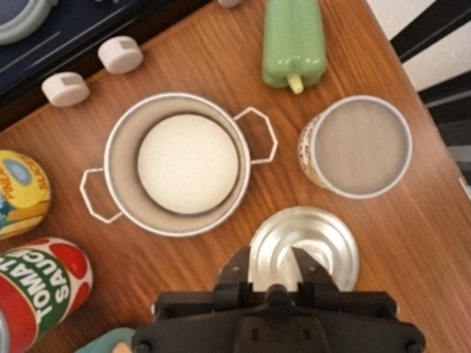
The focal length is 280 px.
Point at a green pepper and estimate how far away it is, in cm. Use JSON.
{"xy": [299, 22], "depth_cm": 18.7}
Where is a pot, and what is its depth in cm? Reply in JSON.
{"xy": [204, 166], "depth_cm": 22.6}
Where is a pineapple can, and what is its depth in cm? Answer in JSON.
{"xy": [12, 175], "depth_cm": 19.4}
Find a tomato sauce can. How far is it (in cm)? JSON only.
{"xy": [10, 280], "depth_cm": 16.5}
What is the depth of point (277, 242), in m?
0.222
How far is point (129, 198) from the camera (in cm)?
20.5
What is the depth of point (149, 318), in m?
0.236
